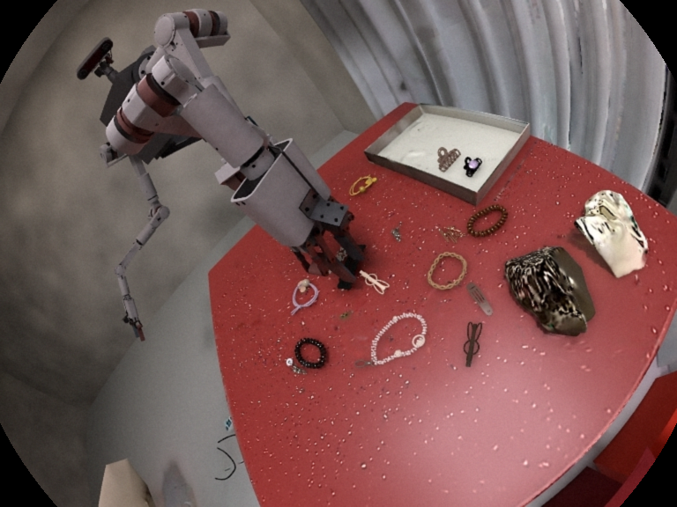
### Determine the distance from the black-spotted white scrunchie seen at [598, 227] to the tan braided hair tie seen at [464, 271].
A: 97 millimeters
B: 195 millimeters
B

### Of the brown coil hair tie seen at [495, 225] and the black-spotted white scrunchie seen at [598, 227], which lies nearer to the camera?
A: the black-spotted white scrunchie
B: the brown coil hair tie
A

### how far is the brown coil hair tie seen at [495, 225] from the white bead strap seen at [396, 354] in real life
A: 147 millimeters
B: 226 millimeters
C: 62 millimeters
D: 96 millimeters
B

### Estimate the distance between the camera and the leopard print scrunchie seen at [562, 309].
A: 422 millimeters
B: 198 millimeters
B

